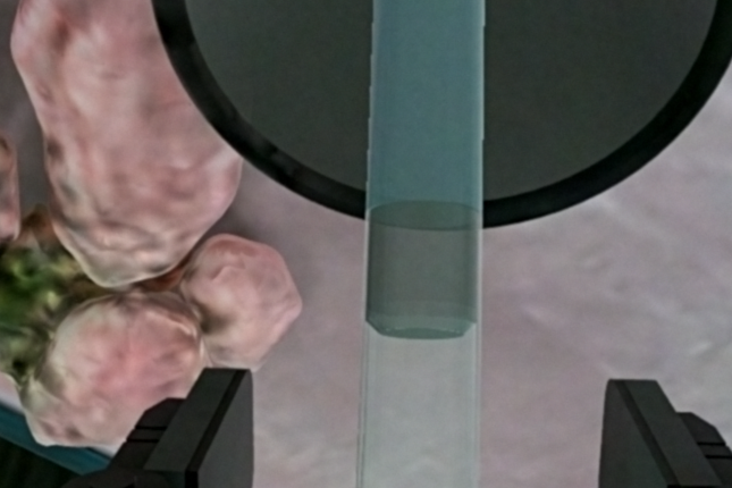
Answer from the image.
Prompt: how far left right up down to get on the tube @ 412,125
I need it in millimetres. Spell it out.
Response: left by three millimetres / up by forty-five millimetres

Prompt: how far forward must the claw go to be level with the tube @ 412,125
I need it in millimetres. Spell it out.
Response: twenty-one millimetres

